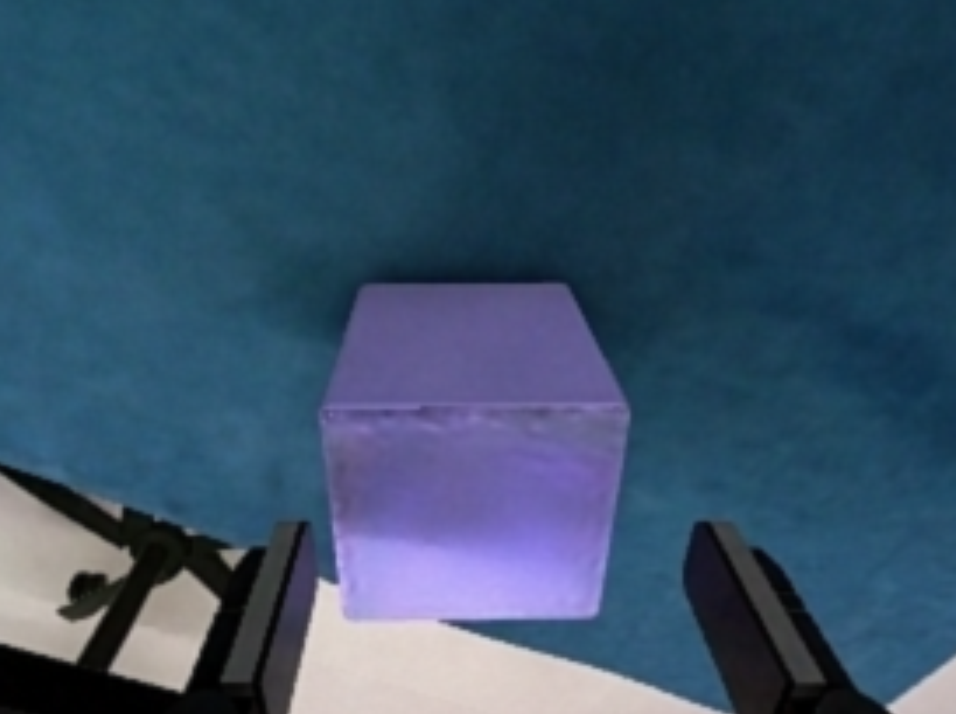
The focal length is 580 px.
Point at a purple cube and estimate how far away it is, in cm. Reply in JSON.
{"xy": [492, 390], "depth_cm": 13.3}
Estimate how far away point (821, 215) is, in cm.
18.5
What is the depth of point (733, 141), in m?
0.175
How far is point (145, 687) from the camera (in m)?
0.721
